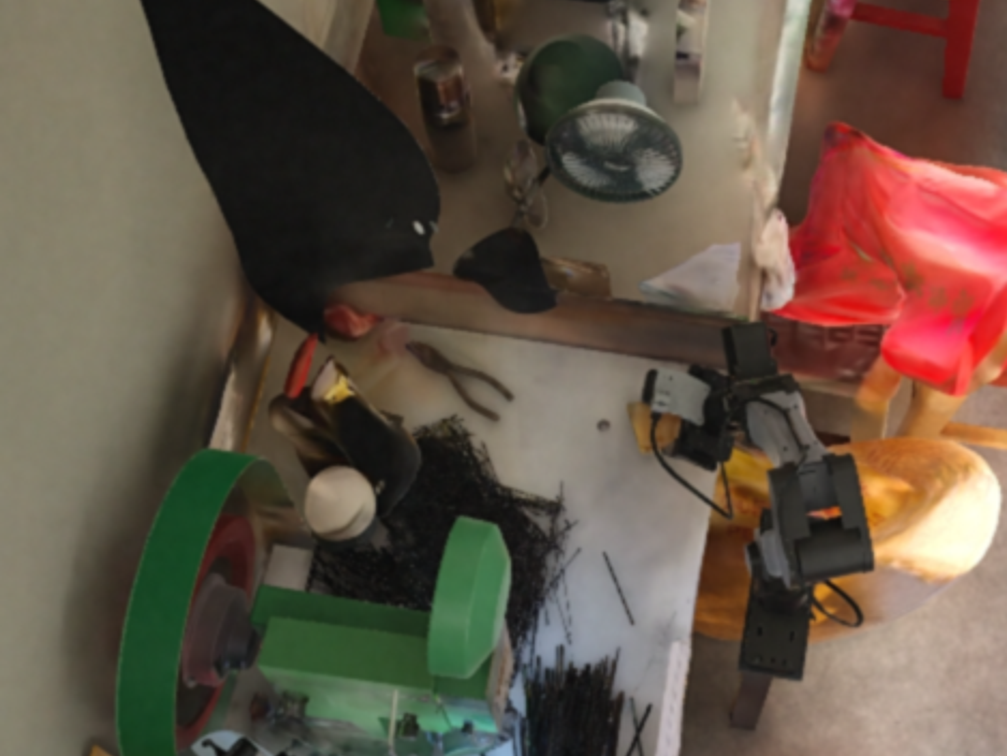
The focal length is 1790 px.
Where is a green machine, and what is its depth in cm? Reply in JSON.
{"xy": [404, 664], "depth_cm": 181.0}
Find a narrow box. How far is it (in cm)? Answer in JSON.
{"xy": [694, 71], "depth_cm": 241.0}
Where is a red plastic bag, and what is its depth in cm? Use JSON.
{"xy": [917, 267], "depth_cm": 247.5}
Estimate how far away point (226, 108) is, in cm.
182.7
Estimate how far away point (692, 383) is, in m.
2.169
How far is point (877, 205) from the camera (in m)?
2.536
